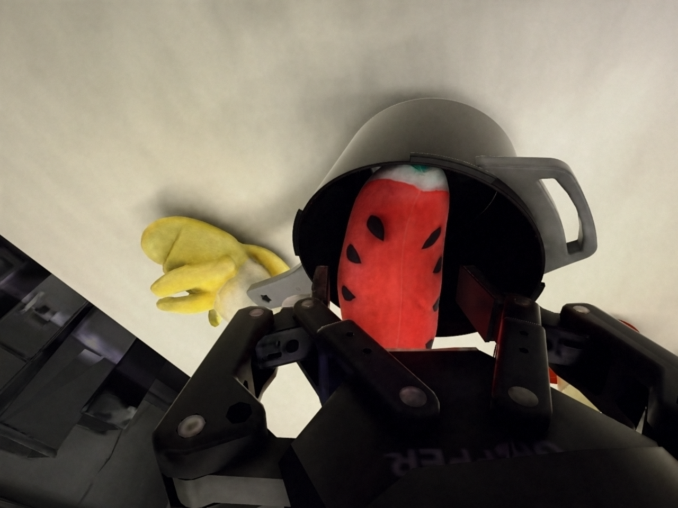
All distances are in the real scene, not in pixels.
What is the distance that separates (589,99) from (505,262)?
0.10 metres

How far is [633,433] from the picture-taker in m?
0.07

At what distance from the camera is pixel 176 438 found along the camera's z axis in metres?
0.07

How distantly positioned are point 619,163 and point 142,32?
28.9 cm

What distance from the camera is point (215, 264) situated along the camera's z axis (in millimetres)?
237

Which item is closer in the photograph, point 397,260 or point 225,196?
point 397,260

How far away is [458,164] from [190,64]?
0.17 meters

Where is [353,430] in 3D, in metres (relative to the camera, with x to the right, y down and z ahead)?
(0.003, 0.040, 0.072)

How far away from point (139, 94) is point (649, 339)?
0.28m

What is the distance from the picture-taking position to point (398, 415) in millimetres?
69

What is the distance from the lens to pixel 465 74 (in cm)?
17.2

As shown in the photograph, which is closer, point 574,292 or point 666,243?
point 666,243

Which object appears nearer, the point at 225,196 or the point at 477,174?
the point at 477,174

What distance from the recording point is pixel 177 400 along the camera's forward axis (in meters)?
0.08

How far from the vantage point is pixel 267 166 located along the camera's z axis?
0.23 m

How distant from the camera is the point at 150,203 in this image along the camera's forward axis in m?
0.27

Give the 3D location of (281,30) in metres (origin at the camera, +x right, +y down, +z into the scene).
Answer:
(-0.031, -0.121, 0.172)

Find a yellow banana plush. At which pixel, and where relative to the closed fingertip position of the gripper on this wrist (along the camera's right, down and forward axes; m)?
(200, 264), offset (-0.130, -0.005, 0.061)
